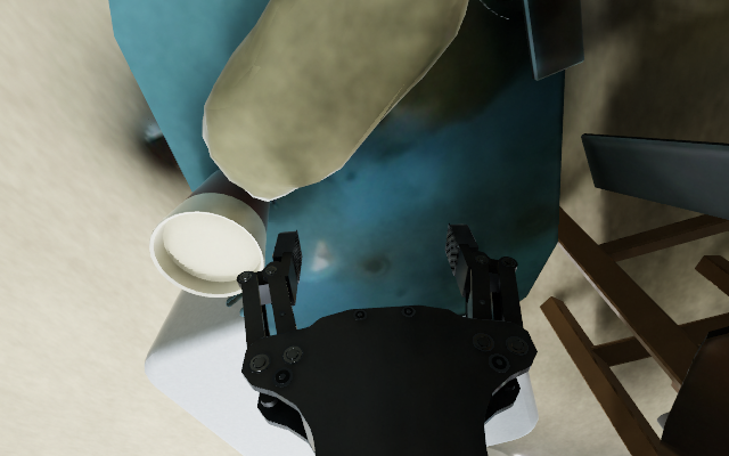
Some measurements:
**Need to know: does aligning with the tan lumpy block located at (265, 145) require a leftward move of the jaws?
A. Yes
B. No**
A

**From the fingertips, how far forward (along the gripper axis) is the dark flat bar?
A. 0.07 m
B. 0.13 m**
A

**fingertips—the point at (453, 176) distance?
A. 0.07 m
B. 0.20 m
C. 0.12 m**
C

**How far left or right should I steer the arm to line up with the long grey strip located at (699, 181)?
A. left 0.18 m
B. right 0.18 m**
B

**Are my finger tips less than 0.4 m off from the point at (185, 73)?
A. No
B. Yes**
B

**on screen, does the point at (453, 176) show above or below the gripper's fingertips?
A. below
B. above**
B

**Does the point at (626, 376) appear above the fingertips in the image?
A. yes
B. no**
B

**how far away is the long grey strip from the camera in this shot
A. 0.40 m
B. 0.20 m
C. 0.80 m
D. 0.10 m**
B

